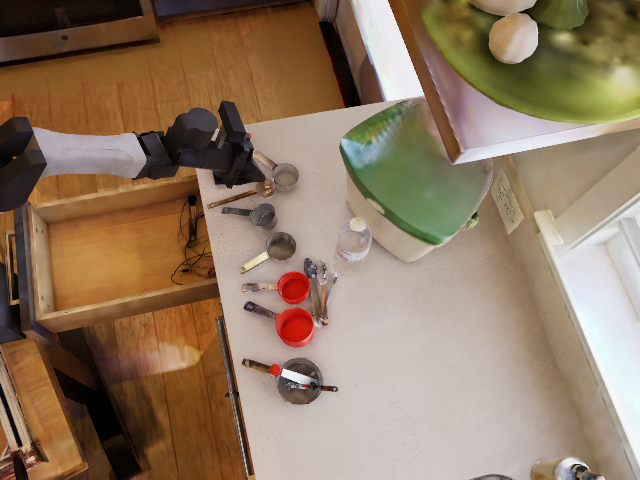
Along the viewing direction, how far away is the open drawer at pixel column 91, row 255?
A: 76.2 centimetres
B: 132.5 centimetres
B
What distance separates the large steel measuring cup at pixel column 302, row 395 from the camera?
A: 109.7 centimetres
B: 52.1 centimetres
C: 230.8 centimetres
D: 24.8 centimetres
A
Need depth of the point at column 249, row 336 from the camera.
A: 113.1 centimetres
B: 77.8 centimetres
A
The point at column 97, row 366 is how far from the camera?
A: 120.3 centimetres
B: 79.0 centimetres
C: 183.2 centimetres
C
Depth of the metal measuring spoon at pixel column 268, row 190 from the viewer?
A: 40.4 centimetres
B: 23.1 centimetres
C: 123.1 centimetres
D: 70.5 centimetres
C
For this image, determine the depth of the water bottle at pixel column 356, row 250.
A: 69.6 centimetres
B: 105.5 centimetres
B
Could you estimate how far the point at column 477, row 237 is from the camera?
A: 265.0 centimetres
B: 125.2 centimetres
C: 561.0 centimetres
B
